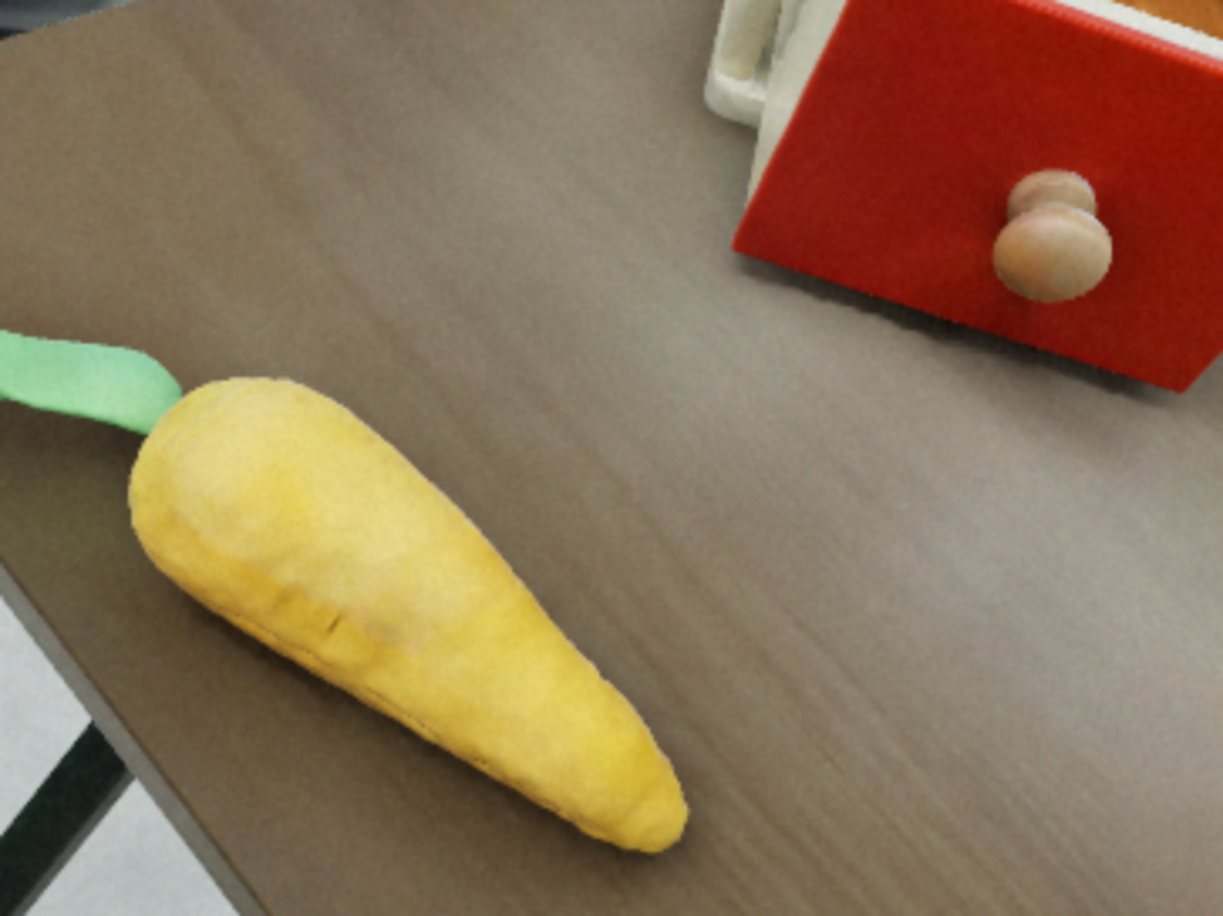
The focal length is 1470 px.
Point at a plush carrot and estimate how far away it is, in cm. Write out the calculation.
Position in the image: (321, 564)
Opposite edges: (207, 605), (309, 390)
Apparent size = sqrt((309 - 207)^2 + (605 - 390)^2) = 238 px
True size: about 3.8 cm
Depth = focal length * true size / apparent size = 1470 * 3.8 / 238 = 23.5 cm
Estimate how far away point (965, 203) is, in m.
0.314
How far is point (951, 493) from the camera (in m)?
0.321
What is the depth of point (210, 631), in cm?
25.0
